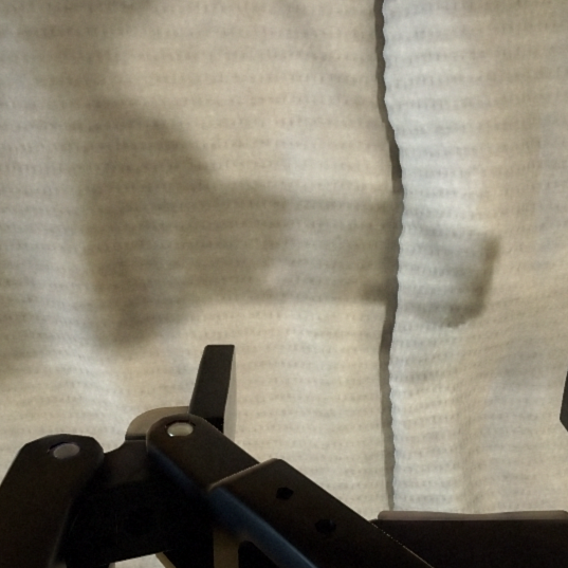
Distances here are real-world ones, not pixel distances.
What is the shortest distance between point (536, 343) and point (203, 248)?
117mm

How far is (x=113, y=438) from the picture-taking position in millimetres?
233

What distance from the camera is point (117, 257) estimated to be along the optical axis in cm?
21.0

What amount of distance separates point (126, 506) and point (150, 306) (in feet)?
0.373

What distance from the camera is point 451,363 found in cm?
21.6

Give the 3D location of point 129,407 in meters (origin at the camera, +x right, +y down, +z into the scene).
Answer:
(-0.053, 0.043, 0.225)

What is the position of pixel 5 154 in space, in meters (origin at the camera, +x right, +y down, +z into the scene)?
(-0.083, -0.038, 0.200)

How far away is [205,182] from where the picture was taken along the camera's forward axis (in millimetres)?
205

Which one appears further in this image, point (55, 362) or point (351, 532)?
point (55, 362)

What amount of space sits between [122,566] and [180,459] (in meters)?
0.171

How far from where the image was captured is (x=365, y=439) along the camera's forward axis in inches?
9.33

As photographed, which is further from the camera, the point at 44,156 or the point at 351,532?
the point at 44,156

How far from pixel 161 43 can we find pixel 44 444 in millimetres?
123

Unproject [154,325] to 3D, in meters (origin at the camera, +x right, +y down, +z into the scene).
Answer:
(-0.043, 0.014, 0.220)

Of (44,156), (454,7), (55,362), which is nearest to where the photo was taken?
(454,7)

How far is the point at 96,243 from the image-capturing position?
20.5 centimetres

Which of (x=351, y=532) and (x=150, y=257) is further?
(x=150, y=257)

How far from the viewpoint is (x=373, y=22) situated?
0.623ft

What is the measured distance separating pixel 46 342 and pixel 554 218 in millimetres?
168

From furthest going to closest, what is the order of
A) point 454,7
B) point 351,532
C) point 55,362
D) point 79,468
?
point 55,362
point 454,7
point 79,468
point 351,532

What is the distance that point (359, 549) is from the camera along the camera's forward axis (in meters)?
0.082

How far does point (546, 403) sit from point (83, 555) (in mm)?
173

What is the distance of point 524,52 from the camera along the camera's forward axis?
0.181 metres
